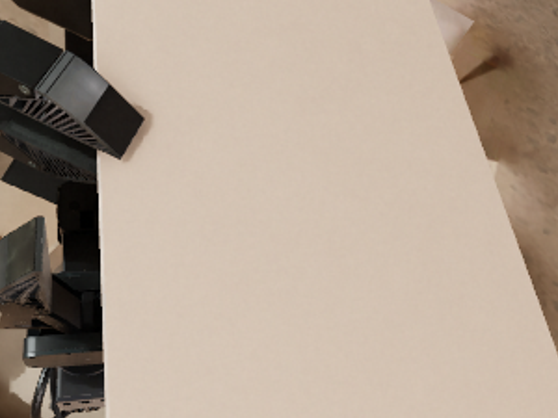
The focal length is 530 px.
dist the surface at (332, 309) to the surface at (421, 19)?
approx. 0.231 m
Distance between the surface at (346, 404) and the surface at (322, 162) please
approx. 0.126 m
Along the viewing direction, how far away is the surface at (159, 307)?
approx. 0.225 m
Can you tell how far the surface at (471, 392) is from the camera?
approx. 0.262 m
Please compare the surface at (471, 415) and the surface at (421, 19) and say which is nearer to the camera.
the surface at (471, 415)
